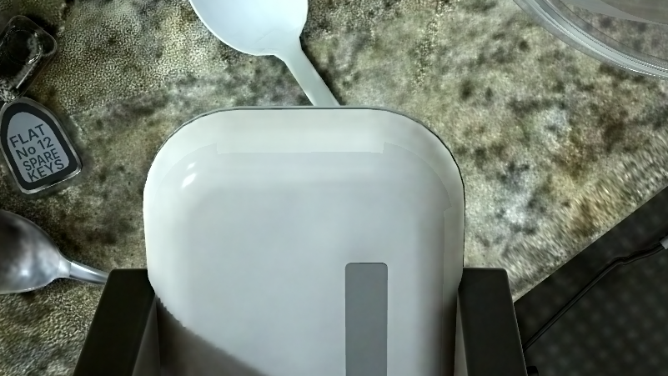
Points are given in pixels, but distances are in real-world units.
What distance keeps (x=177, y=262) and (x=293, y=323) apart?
0.02m

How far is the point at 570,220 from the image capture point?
38.3 cm

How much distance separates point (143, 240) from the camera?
0.39m

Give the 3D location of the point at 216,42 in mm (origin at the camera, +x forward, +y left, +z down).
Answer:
(366, 42, -52)

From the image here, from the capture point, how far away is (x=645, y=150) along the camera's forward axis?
376mm

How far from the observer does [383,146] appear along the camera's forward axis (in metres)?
0.13

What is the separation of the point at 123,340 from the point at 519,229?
0.27 metres

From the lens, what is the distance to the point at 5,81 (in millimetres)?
357

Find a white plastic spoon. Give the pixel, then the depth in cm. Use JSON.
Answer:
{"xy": [262, 20], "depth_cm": 36.1}

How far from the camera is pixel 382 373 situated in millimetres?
138

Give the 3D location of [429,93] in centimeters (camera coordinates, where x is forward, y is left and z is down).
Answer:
(37.1, -3.5, -3.4)

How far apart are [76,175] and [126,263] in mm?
38

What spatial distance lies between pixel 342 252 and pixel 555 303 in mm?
1335

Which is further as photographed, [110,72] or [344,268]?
[110,72]

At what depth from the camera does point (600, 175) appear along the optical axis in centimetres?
37.8

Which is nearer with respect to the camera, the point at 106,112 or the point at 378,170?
the point at 378,170

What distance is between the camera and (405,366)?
138 millimetres

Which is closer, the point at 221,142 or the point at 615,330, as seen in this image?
the point at 221,142
